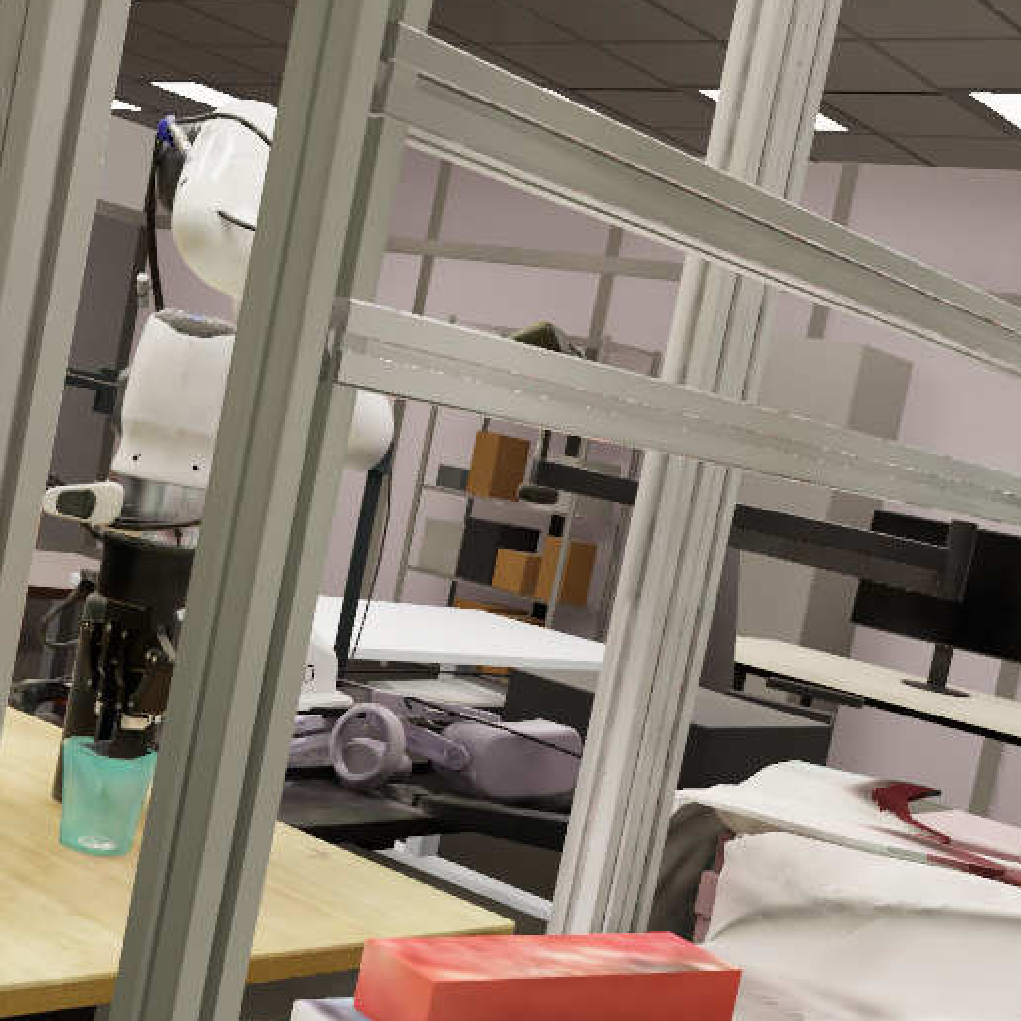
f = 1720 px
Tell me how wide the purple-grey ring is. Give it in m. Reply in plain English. About 0.09 metres across.
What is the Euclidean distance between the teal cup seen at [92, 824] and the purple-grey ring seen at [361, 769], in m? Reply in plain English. Around 0.60 metres, point to point.
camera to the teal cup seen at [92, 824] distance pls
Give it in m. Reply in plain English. Around 1.36 metres.
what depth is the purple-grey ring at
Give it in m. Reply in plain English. Around 1.93 metres.
